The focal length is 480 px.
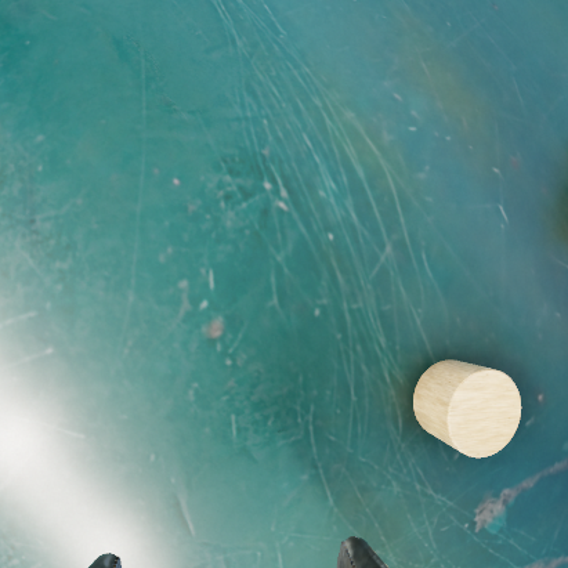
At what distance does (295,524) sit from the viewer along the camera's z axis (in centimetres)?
16.4

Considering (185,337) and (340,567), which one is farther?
(185,337)

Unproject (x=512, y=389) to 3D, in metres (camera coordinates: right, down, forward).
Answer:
(0.076, 0.032, 0.145)

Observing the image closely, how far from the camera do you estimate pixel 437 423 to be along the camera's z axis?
0.492 ft

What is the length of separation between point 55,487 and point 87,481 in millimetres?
13

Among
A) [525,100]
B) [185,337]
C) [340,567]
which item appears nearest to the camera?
[340,567]

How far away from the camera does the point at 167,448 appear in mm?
159

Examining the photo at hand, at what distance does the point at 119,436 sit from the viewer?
157 mm

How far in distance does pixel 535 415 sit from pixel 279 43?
17.8 cm

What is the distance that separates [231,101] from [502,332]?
134 millimetres

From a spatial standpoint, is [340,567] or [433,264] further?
[433,264]

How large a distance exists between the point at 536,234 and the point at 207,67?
0.144 meters

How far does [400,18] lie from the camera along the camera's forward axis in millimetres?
181

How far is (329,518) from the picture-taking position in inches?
6.52

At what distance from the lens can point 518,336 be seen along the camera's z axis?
0.179 meters

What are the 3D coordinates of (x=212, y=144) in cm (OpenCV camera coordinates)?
(-2.4, -5.0, 16.7)

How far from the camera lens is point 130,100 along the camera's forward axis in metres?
0.164
